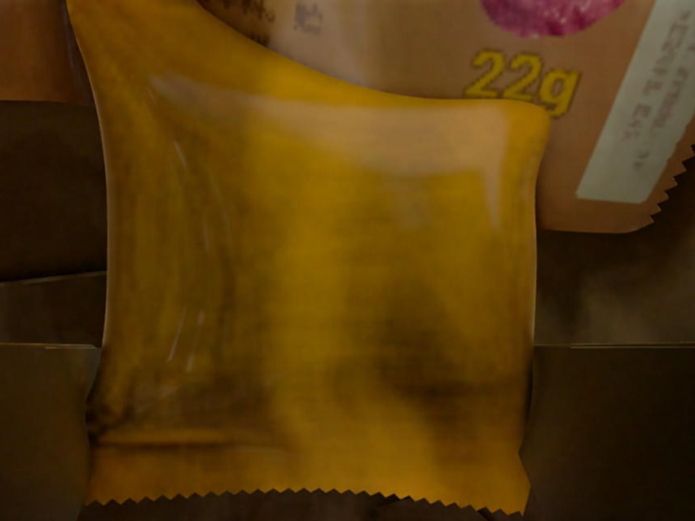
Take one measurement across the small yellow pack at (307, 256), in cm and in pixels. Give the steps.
Actual size ≈ 5.3 cm
Endpoints: (107, 252), (536, 262)
Apparent size = sqrt((536 - 107)^2 + (262 - 252)^2) = 429 px
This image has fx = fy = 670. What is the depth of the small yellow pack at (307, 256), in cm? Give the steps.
Depth = focal length * actual size / apparent size = 670 * 5.3 / 429 = 8.3 cm
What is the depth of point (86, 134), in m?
0.153
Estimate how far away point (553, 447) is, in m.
0.089
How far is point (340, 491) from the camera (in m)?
0.105
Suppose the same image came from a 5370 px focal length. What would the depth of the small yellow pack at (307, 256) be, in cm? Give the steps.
Depth = focal length * actual size / apparent size = 5370 * 5.3 / 429 = 66.3 cm
